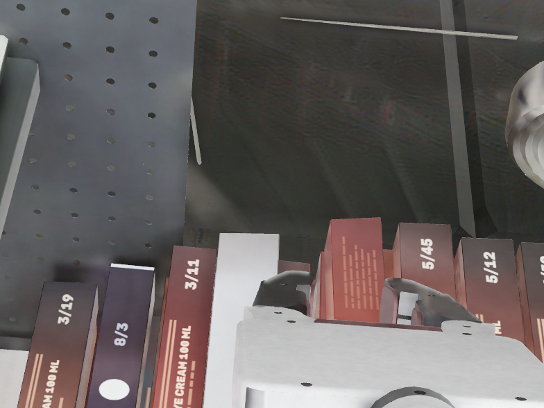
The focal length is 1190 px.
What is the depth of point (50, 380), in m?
0.91
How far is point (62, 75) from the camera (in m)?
0.84
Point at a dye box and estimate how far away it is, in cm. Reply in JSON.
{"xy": [192, 335], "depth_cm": 88.1}
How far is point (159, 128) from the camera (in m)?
0.87
